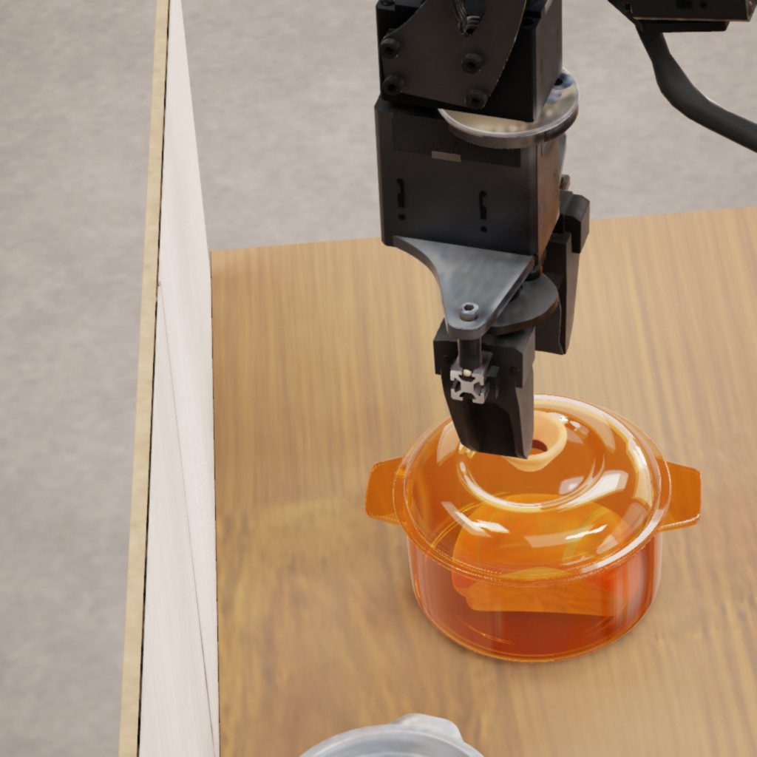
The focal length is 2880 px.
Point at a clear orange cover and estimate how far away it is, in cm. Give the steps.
Position in the image: (602, 475)
Edges: (401, 527), (663, 458)
Apparent size = √((663 − 401)² + (527 − 458)²) = 271 px
Physical size ≈ 8.8 cm
Depth = focal length × physical size ÷ apparent size = 2880 × 8.8 ÷ 271 = 93.5 cm
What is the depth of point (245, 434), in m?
0.998
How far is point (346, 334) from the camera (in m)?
1.036
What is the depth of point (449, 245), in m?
0.837
